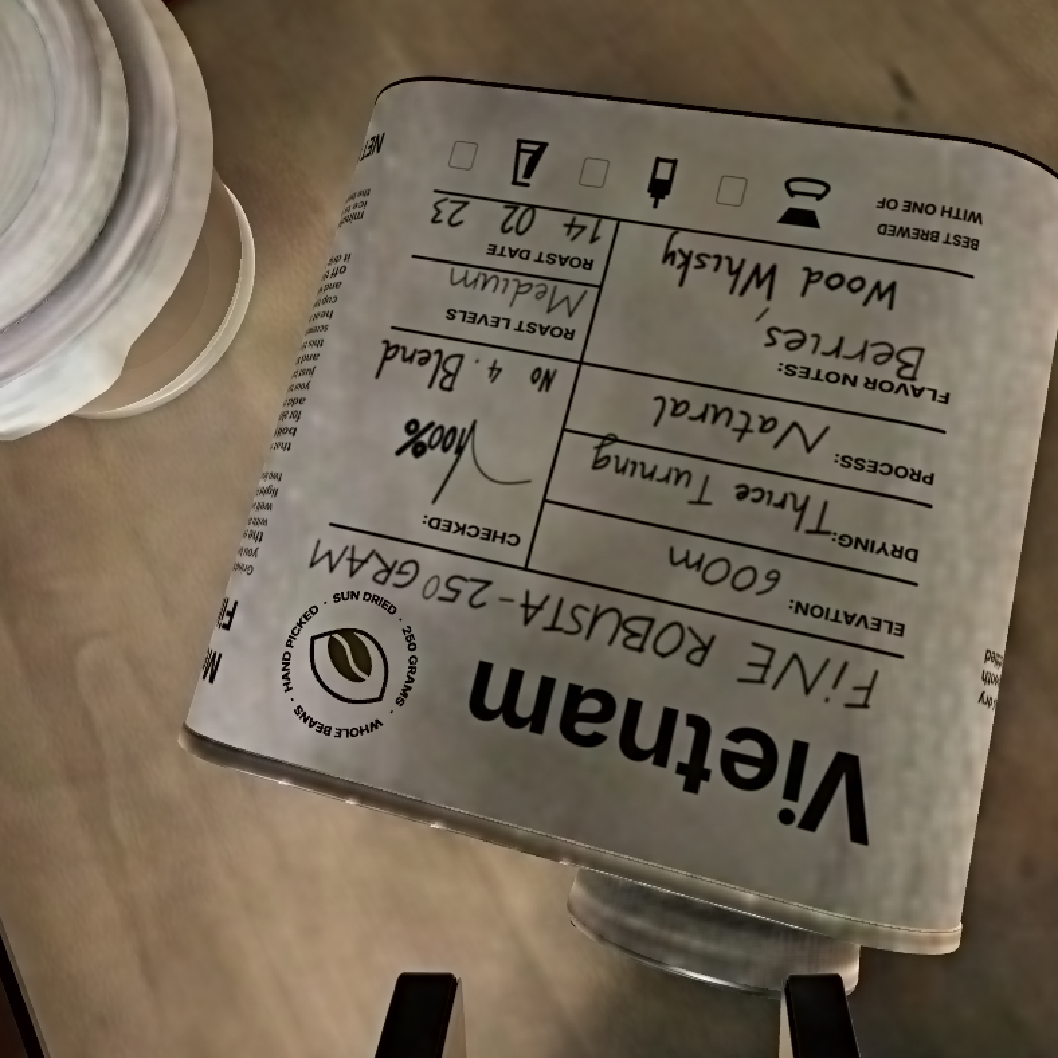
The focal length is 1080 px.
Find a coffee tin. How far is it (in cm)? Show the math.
Location: (528, 506)
Edges: (562, 863), (774, 114)
Apparent size = √((774 - 562)² + (863 - 114)²) = 778 px
Actual size ≈ 10.6 cm
Depth = focal length · actual size / apparent size = 1080 · 10.6 / 778 = 14.7 cm
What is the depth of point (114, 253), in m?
0.172
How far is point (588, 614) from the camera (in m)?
0.143
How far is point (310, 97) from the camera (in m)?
0.243
